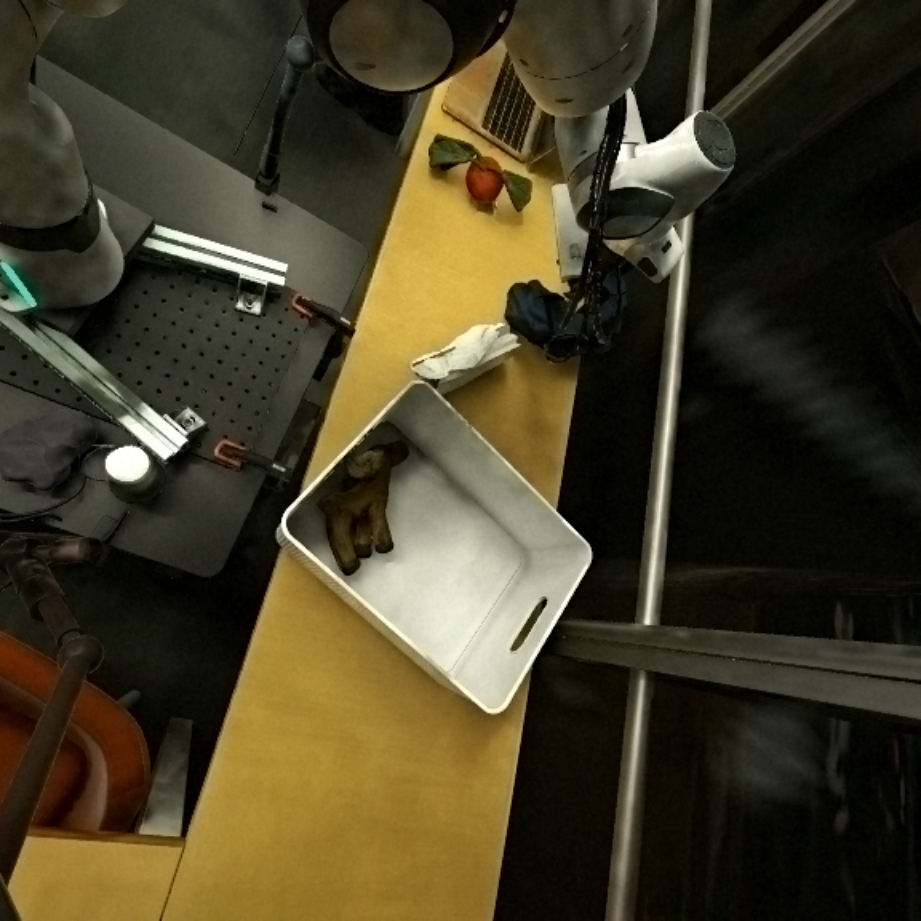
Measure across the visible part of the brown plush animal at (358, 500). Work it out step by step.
Actual size: about 18.9 cm
Edges: (346, 575), (368, 449)
Apparent size = sqrt((368 - 346)^2 + (575 - 449)^2) = 128 px
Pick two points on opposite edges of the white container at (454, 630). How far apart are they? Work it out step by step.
Actual size: about 30.0 cm
Edges: (377, 628), (522, 478)
Apparent size = sqrt((522 - 377)^2 + (628 - 478)^2) = 209 px
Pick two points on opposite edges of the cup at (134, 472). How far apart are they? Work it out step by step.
Actual size: about 6.3 cm
Edges: (109, 485), (156, 462)
Apparent size = sqrt((156 - 109)^2 + (485 - 462)^2) = 52 px
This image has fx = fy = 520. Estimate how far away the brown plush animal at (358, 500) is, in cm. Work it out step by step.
Distance from the camera = focal length * actual size / apparent size = 520 * 18.9 / 128 = 76.8 cm
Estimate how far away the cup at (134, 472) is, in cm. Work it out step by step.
Distance from the camera = focal length * actual size / apparent size = 520 * 6.3 / 52 = 63.0 cm
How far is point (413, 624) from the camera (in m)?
0.824
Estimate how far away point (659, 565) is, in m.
0.832
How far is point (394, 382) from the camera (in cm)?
90.8
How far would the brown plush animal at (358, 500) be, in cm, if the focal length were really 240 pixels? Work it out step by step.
Distance from the camera = focal length * actual size / apparent size = 240 * 18.9 / 128 = 35.4 cm
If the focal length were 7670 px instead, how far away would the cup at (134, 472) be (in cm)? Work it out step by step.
Distance from the camera = focal length * actual size / apparent size = 7670 * 6.3 / 52 = 929.2 cm
